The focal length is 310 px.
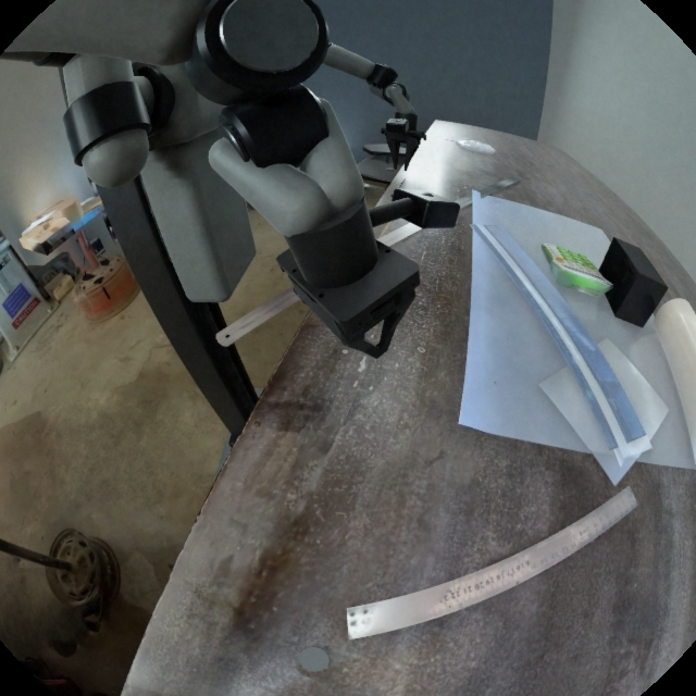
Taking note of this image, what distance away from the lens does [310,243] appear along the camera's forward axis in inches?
6.82

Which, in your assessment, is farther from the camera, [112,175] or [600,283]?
[600,283]

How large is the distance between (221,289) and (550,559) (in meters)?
0.555

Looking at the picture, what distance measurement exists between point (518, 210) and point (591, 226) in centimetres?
23.5

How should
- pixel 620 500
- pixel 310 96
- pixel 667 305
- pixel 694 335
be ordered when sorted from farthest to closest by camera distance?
pixel 667 305 > pixel 694 335 > pixel 620 500 > pixel 310 96

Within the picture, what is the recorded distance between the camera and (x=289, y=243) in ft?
0.605

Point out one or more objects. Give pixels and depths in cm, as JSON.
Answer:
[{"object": "long flat strip", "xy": [604, 370], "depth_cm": 30.2}, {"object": "short steel ruler", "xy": [585, 531], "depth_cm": 19.4}, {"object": "black block", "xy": [637, 271], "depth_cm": 31.5}, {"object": "long steel ruler", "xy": [263, 317], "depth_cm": 39.0}]

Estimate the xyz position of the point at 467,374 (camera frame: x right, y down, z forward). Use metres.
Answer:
(0.125, 0.028, 0.313)

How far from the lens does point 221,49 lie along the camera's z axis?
8.0 cm

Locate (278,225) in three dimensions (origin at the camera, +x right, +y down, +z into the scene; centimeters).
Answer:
(-4.0, -7.0, 16.8)

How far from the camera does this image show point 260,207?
162 mm

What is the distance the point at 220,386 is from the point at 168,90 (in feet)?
2.235

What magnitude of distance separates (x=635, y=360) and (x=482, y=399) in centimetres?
28.5

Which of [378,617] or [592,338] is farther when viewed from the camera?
[592,338]

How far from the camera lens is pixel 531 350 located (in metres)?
0.339

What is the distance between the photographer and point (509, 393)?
0.301m

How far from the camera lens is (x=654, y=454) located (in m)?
0.227

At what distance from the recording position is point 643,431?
24.1 centimetres
